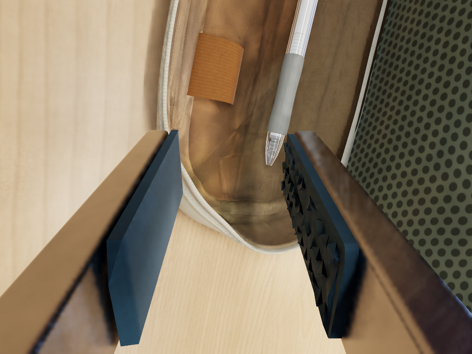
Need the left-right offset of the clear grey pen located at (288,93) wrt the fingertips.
Should be 3.0 cm to the right.
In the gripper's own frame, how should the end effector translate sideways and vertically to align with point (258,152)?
The in-plane displacement from the gripper axis to point (258,152) amounts to 1.4 cm to the right and 2.7 cm down.
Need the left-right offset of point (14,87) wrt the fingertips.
Should be 7.3 cm to the left.
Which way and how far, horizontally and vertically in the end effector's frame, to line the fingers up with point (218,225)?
It's 0.7 cm to the left and 4.9 cm down in the gripper's frame.
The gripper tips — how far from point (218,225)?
Around 6.4 cm, I'd say.
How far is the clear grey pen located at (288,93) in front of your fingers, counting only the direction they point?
About 8.4 cm along the axis.
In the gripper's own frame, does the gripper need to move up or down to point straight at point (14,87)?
In the gripper's frame, the vertical direction toward point (14,87) is up.
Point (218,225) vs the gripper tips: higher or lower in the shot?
In the shot, point (218,225) appears lower than the gripper tips.
